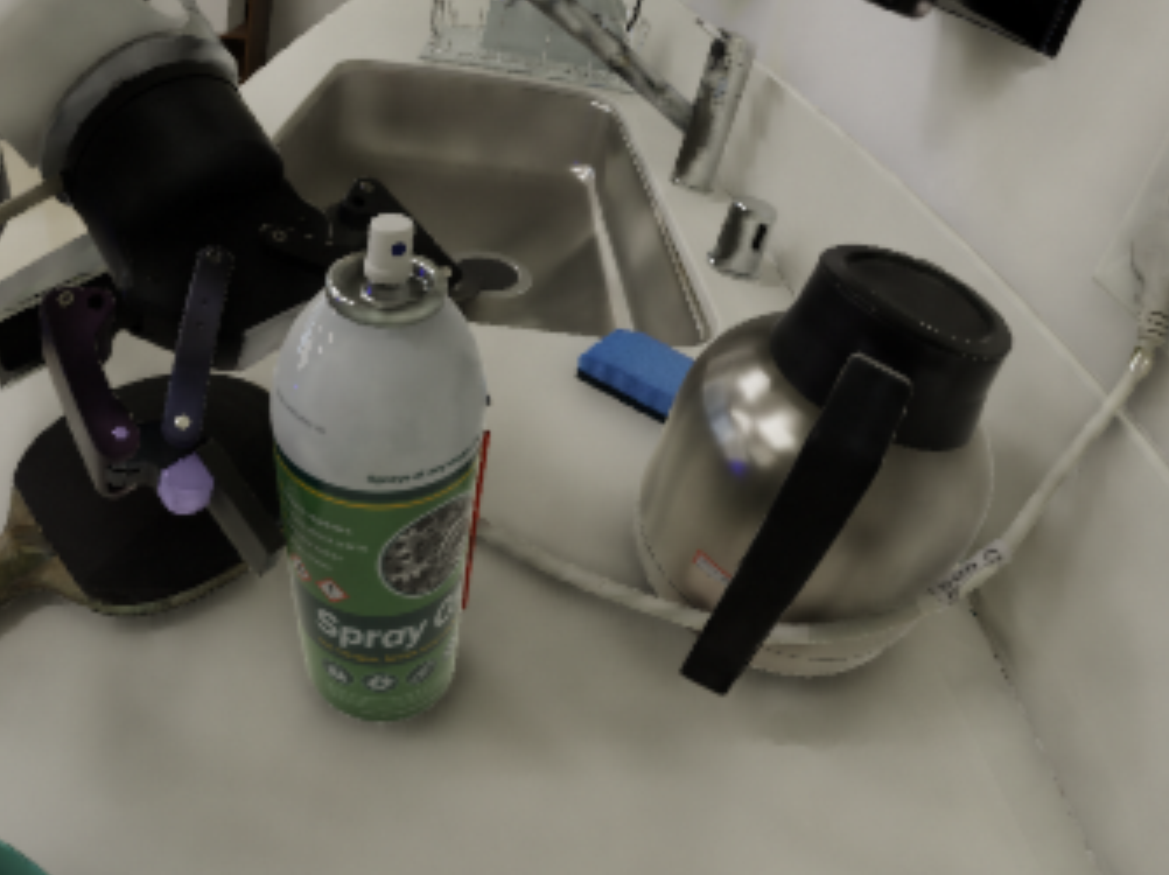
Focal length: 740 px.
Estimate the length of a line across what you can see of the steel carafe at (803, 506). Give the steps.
Physical size ≈ 15.4 cm
Edge pixels: (710, 691), (895, 328)
Size in the image = sqrt((895 - 710)^2 + (691 - 328)^2) = 407 px
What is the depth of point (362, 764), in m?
0.250
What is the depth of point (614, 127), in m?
1.021
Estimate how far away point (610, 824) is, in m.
0.265
